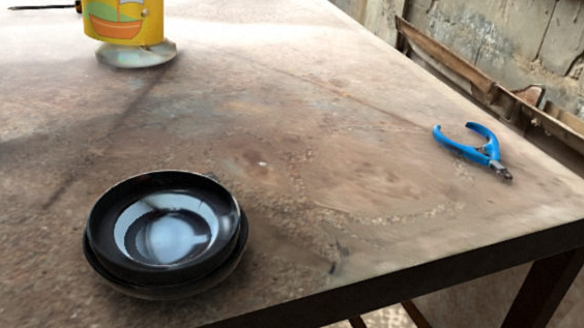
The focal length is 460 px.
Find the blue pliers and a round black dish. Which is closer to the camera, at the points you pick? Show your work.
Blue pliers: at (496, 167), depth ≈ 44.0 cm
Round black dish: at (190, 212), depth ≈ 33.7 cm
Comparison: 33.7 < 44.0
Answer: round black dish
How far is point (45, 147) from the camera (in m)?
0.41
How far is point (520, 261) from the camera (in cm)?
40.5
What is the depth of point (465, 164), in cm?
45.3
